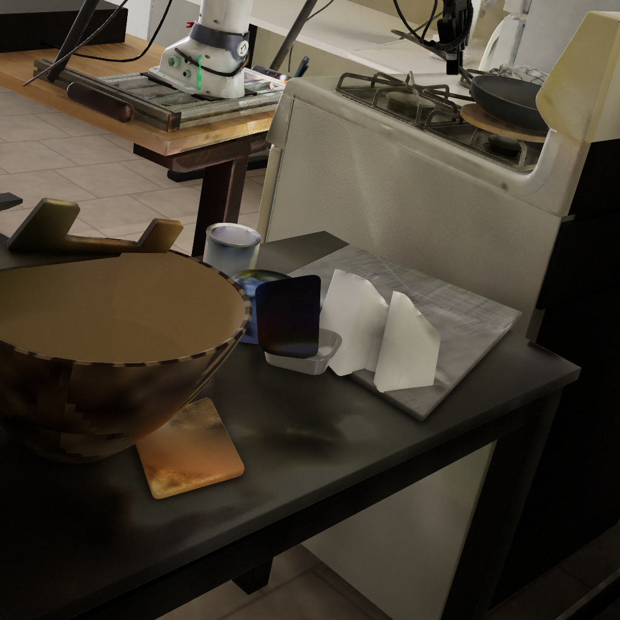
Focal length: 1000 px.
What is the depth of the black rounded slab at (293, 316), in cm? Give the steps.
Real size ≈ 8.2 cm
Endpoints: (256, 316), (319, 316)
Size in pixels = 319 − 256 = 63 px
Distance = focal length × real size ÷ size in pixels = 1000 × 8.2 ÷ 63 = 130.2 cm
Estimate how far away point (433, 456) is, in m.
1.21
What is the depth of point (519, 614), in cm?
204.2
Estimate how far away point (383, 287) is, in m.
1.50
